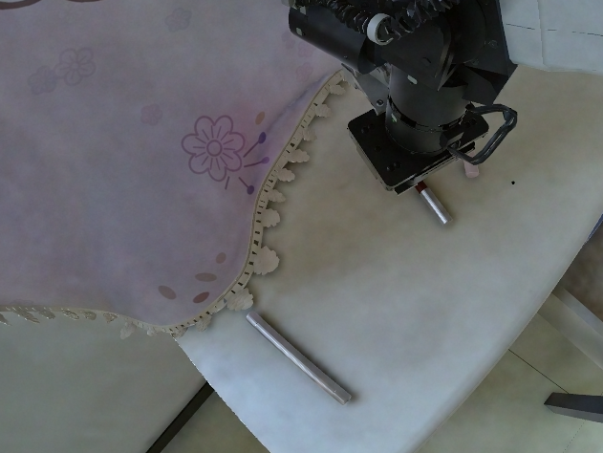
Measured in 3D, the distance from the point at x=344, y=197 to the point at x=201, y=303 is eighteen centimetres.
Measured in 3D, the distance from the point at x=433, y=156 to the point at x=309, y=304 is eighteen centimetres.
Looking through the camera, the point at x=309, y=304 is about thirty-nine centimetres away.
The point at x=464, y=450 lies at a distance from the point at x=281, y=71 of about one hundred centimetres.
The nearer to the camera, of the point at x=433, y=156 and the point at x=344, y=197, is the point at x=433, y=156.
